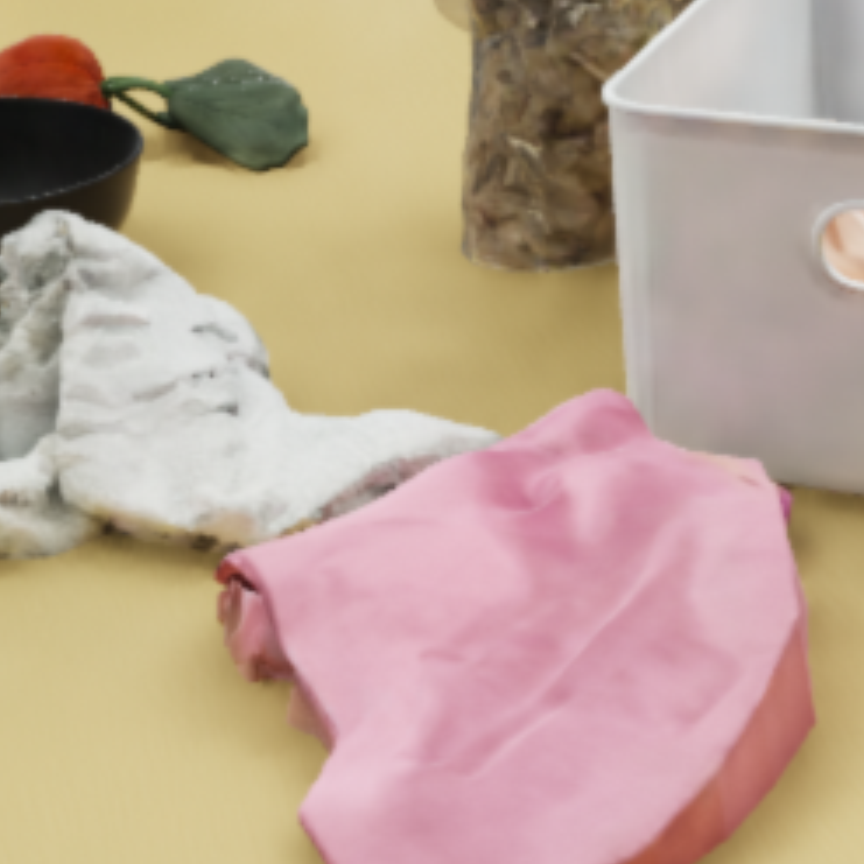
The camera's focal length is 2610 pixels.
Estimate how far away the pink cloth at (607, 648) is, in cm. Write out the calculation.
True span: about 17.9 cm
Edge pixels: (315, 781), (797, 563)
Span in the image = sqrt((797 - 315)^2 + (781 - 563)^2) = 529 px
Distance from the camera = focal length * true span / span in the image = 2610 * 17.9 / 529 = 88.3 cm
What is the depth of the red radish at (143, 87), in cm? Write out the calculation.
True span: about 17.8 cm
Edge pixels: (0, 49), (307, 132)
Span in the image = sqrt((307 - 0)^2 + (132 - 49)^2) = 318 px
Distance from the camera = focal length * true span / span in the image = 2610 * 17.8 / 318 = 146.1 cm
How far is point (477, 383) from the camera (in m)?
1.178
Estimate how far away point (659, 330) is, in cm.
105.9
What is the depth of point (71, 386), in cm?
104.7
